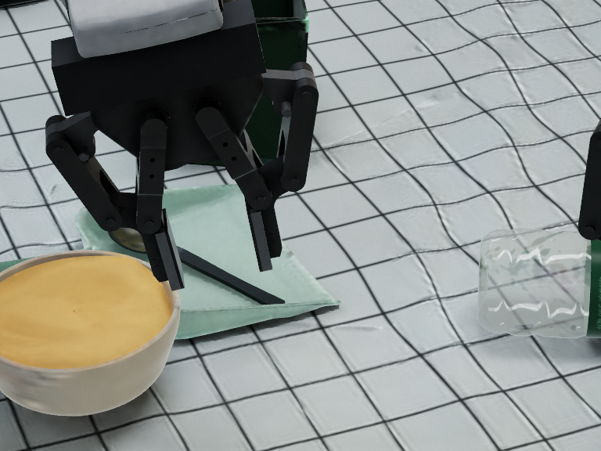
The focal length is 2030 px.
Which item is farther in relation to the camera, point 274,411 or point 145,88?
point 274,411

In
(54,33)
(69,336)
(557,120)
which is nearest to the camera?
(69,336)

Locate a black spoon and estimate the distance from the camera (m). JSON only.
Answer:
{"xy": [188, 257], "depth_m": 1.248}

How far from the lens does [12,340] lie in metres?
1.10

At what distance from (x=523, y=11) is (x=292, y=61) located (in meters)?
0.29

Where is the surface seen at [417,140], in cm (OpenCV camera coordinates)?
(8.0, -5.8, 138.4)

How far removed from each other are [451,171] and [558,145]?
0.266ft

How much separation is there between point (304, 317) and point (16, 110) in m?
0.33

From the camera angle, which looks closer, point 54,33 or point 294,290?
point 294,290

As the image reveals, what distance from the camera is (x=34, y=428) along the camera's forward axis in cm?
112.3

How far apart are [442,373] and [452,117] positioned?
296 millimetres

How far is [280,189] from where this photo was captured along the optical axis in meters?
1.00

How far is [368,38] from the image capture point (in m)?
1.51

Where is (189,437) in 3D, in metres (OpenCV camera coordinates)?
(-0.061, 0.116, 1.112)

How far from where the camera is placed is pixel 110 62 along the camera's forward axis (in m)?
0.88

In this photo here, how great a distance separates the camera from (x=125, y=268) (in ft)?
3.79

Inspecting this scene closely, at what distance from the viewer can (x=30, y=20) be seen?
1.54 metres

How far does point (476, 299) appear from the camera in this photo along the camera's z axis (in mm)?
1223
